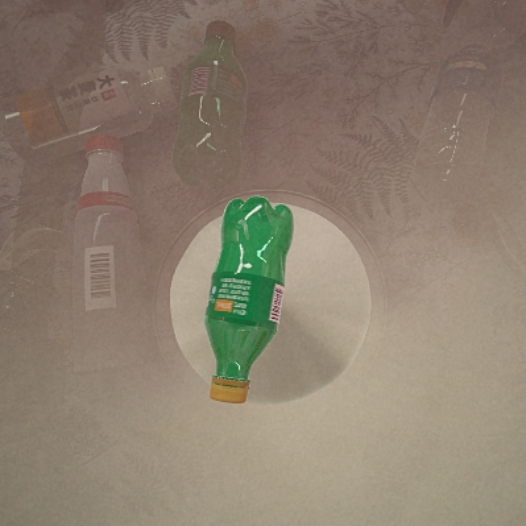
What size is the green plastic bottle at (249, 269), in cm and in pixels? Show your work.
True size ≈ 14.4 cm
Endpoints: (231, 379), (262, 196)
Size in pixels = √((262 − 231)² + (379 − 196)²) = 186 px
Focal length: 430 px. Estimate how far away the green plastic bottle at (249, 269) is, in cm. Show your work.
Distance = focal length × true size / size in pixels = 430 × 14.4 / 186 = 33.3 cm
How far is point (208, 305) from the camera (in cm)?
34.1
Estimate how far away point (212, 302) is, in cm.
33.6
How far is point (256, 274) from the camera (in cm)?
33.2
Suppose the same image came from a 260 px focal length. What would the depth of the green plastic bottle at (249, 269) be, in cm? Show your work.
Distance = focal length × true size / size in pixels = 260 × 14.4 / 186 = 20.1 cm
